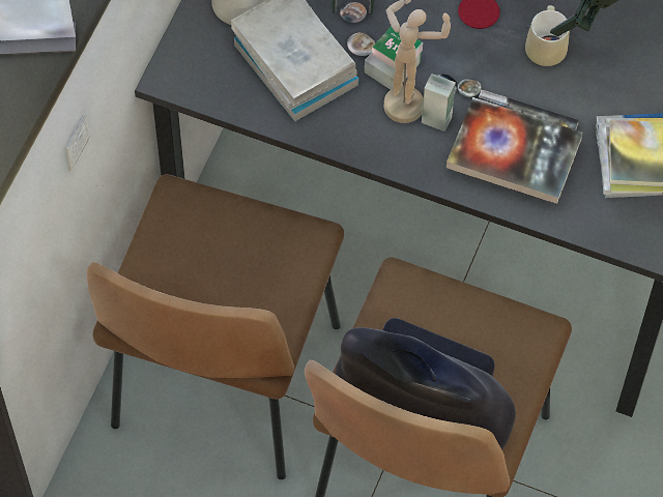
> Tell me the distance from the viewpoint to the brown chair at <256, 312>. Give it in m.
Around 4.12 metres
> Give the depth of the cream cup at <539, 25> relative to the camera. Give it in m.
Around 4.56 metres
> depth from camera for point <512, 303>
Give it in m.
Around 4.58 metres
